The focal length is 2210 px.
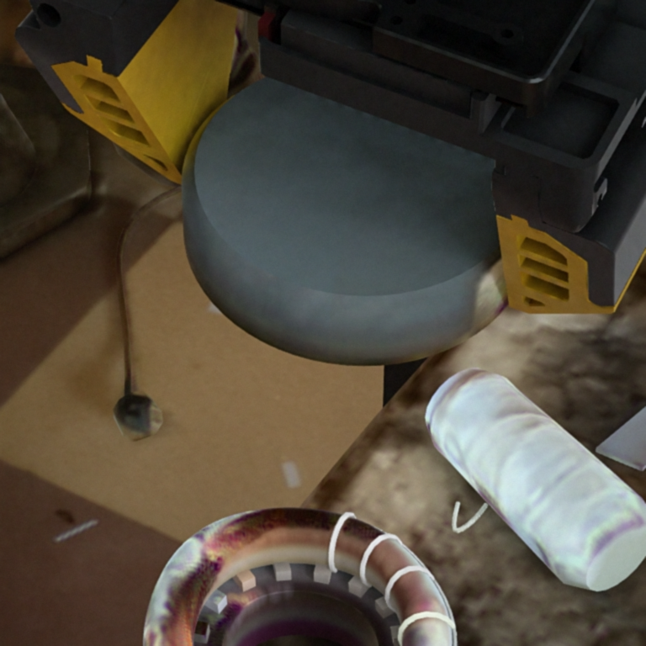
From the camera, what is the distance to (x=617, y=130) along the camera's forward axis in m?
0.419

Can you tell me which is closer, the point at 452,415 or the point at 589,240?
the point at 589,240

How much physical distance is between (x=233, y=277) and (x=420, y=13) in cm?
9.0

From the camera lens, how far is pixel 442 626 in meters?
0.589

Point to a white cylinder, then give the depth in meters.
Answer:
(510, 433), 0.658 meters

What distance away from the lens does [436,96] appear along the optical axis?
41.8 cm

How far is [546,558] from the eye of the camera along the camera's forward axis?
0.646 metres

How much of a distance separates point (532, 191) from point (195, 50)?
106 millimetres

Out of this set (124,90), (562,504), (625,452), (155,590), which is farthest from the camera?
(625,452)

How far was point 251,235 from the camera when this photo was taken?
1.586 ft

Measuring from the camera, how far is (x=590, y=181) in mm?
416

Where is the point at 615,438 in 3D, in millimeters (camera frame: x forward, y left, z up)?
(697, -92, -36)

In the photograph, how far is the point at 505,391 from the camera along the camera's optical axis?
26.42 inches

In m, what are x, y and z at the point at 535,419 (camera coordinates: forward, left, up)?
(0.662, -0.064, -0.029)

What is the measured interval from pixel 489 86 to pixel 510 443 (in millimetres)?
261

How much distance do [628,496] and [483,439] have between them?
0.158 ft

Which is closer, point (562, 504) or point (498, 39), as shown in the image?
point (498, 39)

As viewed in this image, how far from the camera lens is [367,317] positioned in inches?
18.68
